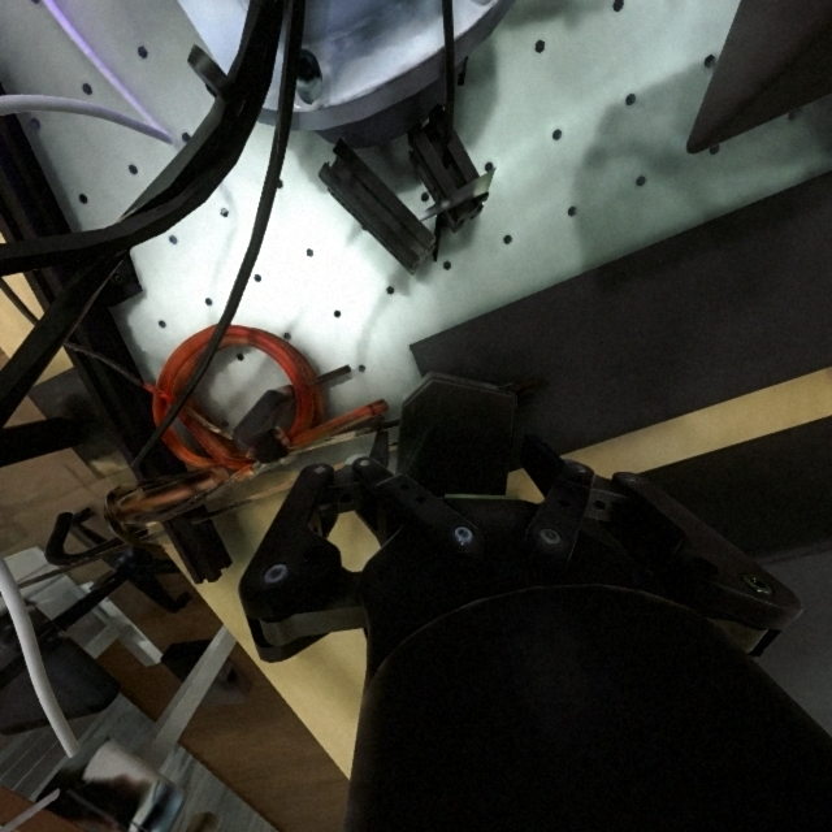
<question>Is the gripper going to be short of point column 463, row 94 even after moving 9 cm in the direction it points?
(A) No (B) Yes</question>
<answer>(A) No</answer>
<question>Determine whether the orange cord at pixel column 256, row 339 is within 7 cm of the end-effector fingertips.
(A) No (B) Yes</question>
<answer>(A) No</answer>
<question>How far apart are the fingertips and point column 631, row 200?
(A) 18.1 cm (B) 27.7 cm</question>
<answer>(A) 18.1 cm</answer>
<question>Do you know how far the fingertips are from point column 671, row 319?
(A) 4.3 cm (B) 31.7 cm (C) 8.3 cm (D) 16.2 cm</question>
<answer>(D) 16.2 cm</answer>
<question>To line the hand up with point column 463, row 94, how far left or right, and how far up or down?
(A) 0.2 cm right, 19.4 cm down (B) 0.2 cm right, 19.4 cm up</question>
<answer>(B) 0.2 cm right, 19.4 cm up</answer>
